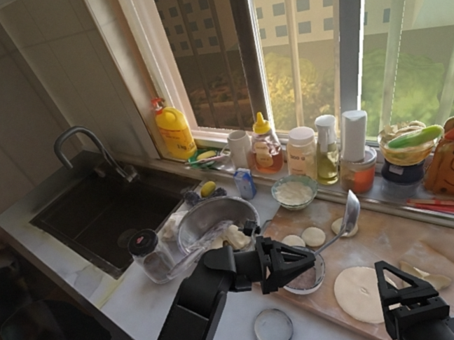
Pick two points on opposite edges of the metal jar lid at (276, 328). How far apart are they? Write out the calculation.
Real size ~ 8.6 cm
Opposite edges: (253, 328), (293, 328)
Size in pixels = 293 - 253 = 40 px
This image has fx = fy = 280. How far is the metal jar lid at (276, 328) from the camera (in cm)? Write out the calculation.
Distance = focal length * real size / size in pixels = 280 * 8.6 / 40 = 60.2 cm
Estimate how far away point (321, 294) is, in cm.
63.6
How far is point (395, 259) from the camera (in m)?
0.64
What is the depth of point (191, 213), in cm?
88.6
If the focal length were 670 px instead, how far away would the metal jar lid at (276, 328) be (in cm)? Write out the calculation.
Distance = focal length * real size / size in pixels = 670 * 8.6 / 40 = 144.1 cm
